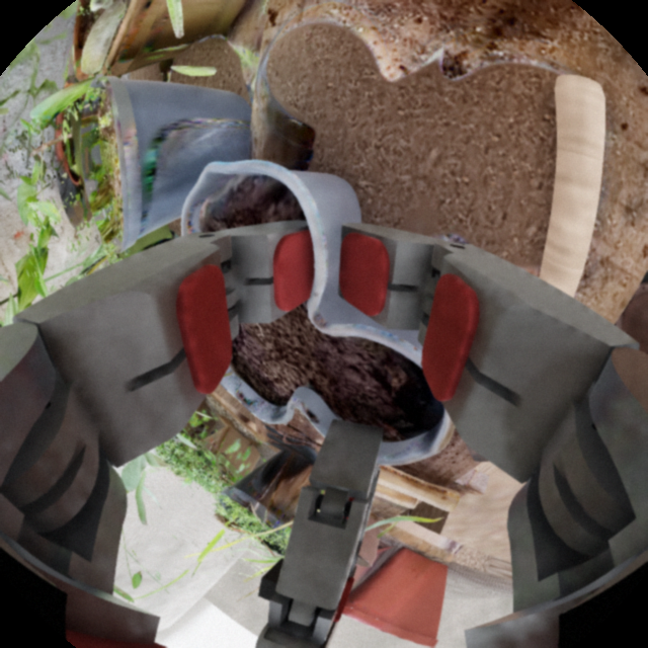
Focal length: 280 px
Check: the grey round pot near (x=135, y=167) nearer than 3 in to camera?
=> nope
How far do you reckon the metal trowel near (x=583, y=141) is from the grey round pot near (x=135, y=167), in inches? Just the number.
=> 8.2
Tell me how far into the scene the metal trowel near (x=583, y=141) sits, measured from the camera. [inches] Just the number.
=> 2.3
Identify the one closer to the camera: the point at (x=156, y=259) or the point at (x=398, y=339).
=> point at (x=156, y=259)
